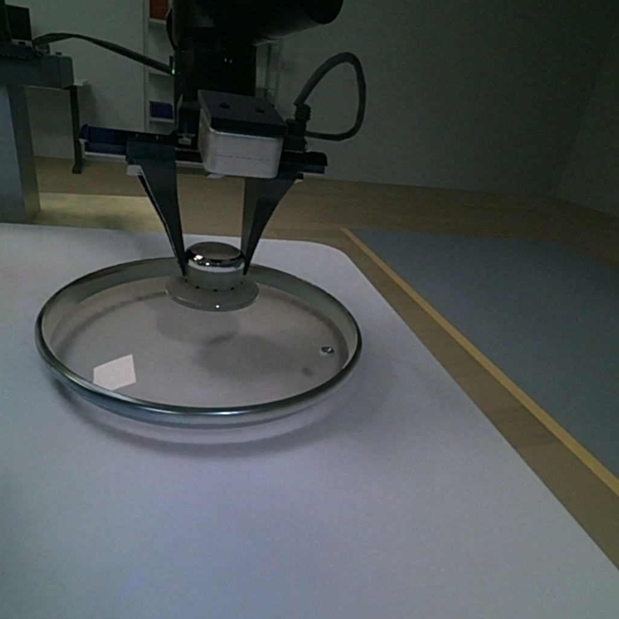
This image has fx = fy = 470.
Q1. What distance is the spot at x=362, y=499 from the camera at?
A1. approximately 25.4 cm

Q2. What distance is the spot at x=261, y=565 from the camera at?
A2. approximately 21.1 cm

Q3. What distance is the clear glass pot lid at x=193, y=371 from the camera at?
A3. approximately 27.8 cm

Q4. What distance is the spot at x=313, y=260 from the camera at?
A4. approximately 59.6 cm

Q5. What distance is the spot at x=416, y=527 from the camera at?
A5. approximately 24.2 cm

Q6. What distance is the spot at x=168, y=541 from the camera at?
A6. approximately 21.6 cm

Q7. I'd like to know which is nearer the camera: the spot at x=118, y=398 or the spot at x=267, y=215.
A7. the spot at x=118, y=398

Q8. I need the actual distance from the spot at x=267, y=215 to the clear glass pot lid at x=193, y=371, not the on-screen one.
A8. approximately 13.0 cm

